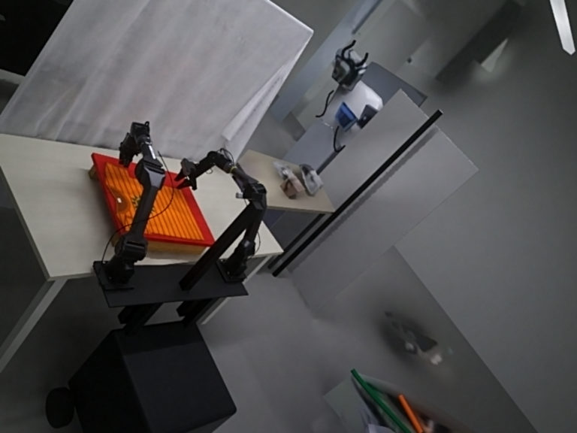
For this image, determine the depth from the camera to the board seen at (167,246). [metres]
About 1.95 m

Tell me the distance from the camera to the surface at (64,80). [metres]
About 1.79 m

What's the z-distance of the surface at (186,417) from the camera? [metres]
About 1.74 m

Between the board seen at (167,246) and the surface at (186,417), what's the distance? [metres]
About 0.68 m

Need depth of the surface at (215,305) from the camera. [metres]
About 2.84 m

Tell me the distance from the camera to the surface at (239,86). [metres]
About 2.41 m

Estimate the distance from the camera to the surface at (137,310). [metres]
About 1.78 m

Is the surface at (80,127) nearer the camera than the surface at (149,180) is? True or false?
False

